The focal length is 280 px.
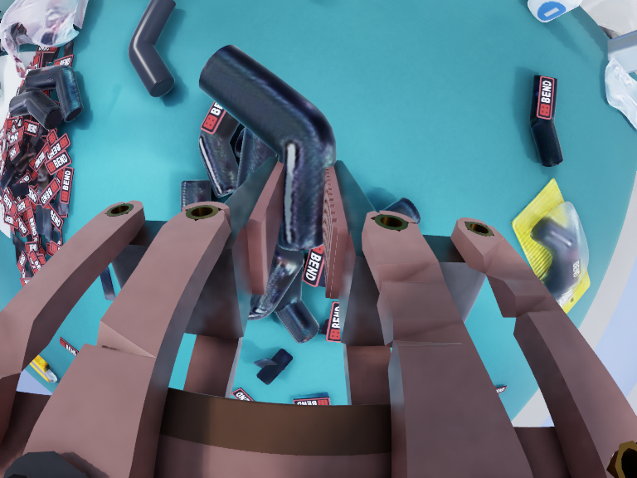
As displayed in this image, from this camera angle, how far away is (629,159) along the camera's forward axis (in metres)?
0.184

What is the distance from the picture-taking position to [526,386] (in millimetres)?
248

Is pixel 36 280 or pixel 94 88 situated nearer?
pixel 36 280

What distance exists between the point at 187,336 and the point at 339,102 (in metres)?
0.231

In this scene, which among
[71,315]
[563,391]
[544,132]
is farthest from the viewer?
[71,315]

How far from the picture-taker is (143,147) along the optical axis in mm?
190

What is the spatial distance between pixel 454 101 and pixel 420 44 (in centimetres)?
5.2

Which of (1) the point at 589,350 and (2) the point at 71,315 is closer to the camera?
(1) the point at 589,350

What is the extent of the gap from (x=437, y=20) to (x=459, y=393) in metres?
0.252

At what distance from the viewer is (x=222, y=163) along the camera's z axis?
0.568 ft

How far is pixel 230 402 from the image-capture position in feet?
0.074

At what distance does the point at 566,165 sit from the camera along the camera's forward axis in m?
0.190

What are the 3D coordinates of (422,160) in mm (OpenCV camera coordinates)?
(76, -57, 193)

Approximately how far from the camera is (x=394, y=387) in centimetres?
2.3

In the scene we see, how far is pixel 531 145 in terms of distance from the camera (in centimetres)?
18.8

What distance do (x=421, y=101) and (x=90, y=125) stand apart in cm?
28.0

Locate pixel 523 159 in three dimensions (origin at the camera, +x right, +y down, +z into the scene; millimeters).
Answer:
(174, -67, 191)
